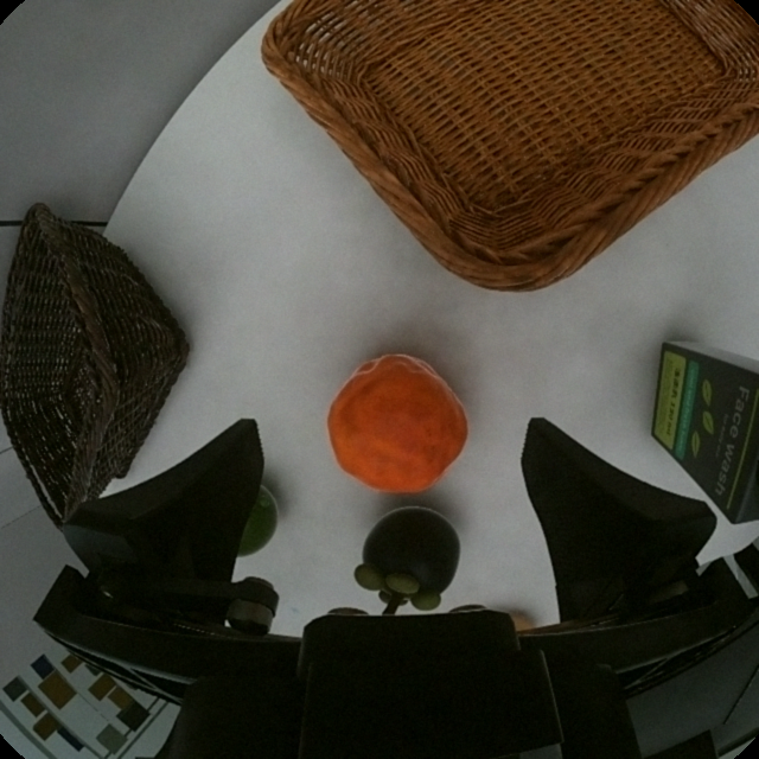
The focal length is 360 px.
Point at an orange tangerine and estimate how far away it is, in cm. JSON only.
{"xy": [372, 420], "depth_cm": 16.0}
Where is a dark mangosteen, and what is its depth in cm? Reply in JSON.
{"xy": [403, 574], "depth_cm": 17.9}
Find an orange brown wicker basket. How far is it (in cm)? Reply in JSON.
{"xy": [544, 250], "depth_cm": 11.6}
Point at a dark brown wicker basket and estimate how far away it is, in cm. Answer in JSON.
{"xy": [140, 319], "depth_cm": 20.7}
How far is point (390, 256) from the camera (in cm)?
20.2
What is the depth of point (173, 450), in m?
0.294
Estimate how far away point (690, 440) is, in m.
0.130
